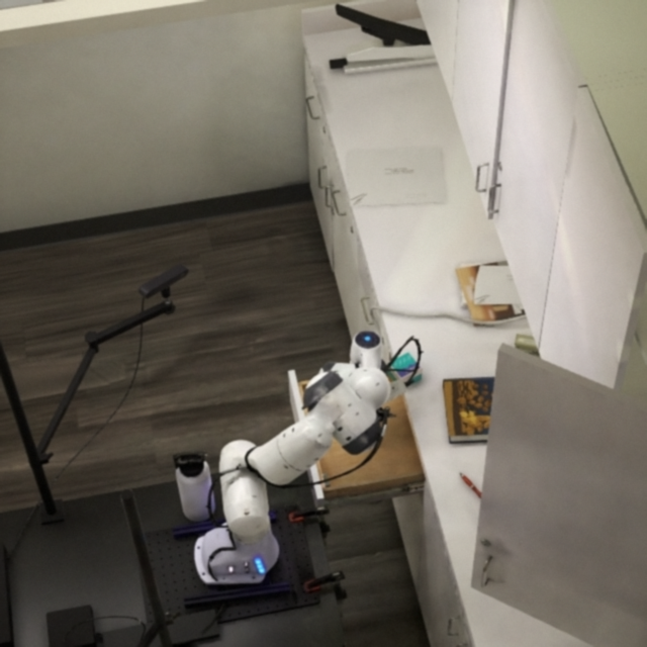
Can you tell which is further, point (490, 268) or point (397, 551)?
point (397, 551)

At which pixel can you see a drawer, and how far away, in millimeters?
(352,239), 4806 millimeters

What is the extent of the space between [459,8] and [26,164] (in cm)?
205.2

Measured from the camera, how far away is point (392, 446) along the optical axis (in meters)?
4.342

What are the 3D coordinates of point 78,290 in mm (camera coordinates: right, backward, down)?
(-921, -5632, -123)

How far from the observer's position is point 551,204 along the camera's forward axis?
11.134 feet

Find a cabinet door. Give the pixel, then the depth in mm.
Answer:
(528, 222), 3637 mm

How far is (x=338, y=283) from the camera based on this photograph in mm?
5449

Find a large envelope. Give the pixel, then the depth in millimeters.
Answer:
(424,165), 4789 millimeters

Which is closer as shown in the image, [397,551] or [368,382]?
[368,382]

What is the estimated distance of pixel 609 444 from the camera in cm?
268.0

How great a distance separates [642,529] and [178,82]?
2.941m

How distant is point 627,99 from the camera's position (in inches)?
118.32

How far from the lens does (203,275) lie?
5.662 meters

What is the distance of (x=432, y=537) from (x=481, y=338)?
60.5 cm

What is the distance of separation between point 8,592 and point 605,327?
1793mm

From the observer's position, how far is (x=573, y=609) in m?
3.194

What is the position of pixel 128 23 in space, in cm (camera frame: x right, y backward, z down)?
(-41.4, -318.9, -63.8)

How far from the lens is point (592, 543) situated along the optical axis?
116.43 inches

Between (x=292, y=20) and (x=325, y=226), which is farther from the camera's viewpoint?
(x=325, y=226)
